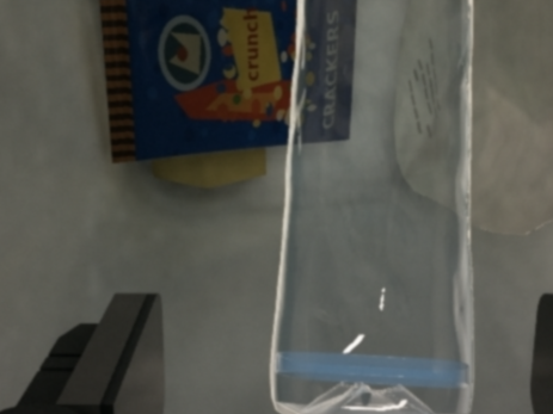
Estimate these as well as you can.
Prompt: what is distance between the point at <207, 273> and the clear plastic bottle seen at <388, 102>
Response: Approximately 129 mm

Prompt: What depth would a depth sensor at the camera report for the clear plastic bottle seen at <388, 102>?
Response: Approximately 224 mm

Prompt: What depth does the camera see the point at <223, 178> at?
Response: Approximately 358 mm

